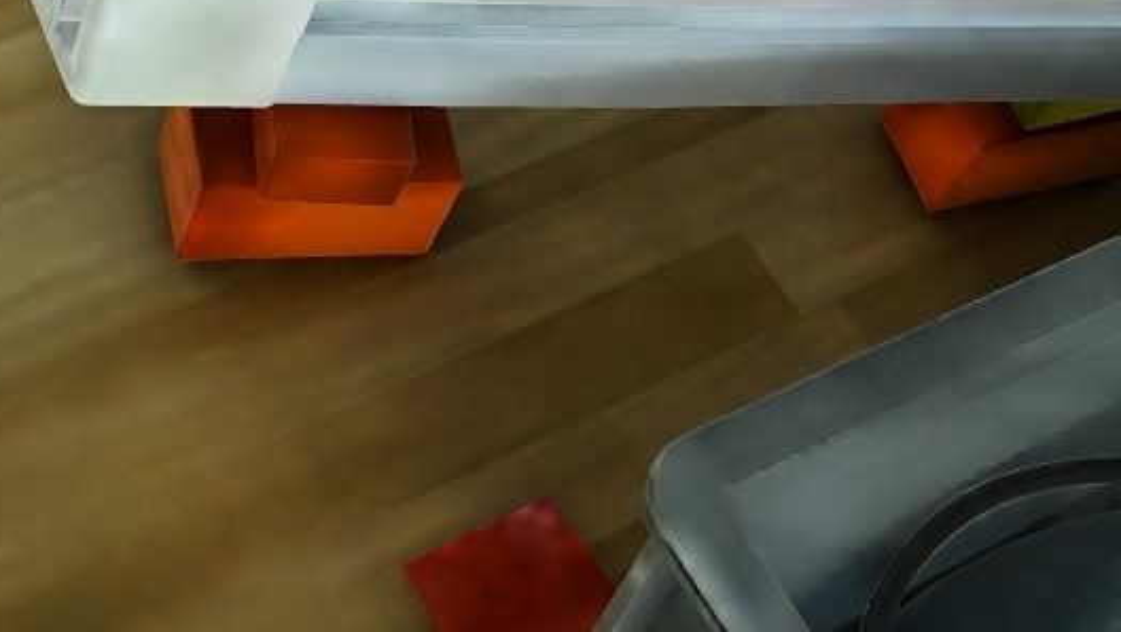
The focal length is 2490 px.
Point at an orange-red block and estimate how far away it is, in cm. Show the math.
Position in the image: (384, 155)
Opposite edges: (165, 183), (461, 177)
Span in pixels = √((461 − 165)² + (183 − 177)²) = 296 px
Physical span ≈ 6.8 cm
Distance = focal length × physical span ÷ span in pixels = 2490 × 6.8 ÷ 296 = 57.2 cm
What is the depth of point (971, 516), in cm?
42.5
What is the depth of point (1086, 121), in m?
0.635
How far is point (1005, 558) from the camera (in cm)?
52.9
